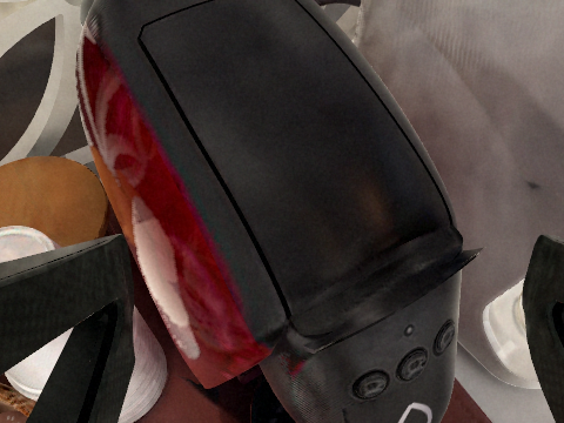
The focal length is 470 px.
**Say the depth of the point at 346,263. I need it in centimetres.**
The camera is 14.6cm from the point at 346,263.

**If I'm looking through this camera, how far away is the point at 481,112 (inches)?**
The depth is 10.2in.

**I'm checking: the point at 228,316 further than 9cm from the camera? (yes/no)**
yes

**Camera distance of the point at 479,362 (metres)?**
I'd estimate 0.373m.

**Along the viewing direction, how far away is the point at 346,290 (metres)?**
About 0.150m.

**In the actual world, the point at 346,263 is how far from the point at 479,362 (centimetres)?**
Just about 28.4cm.

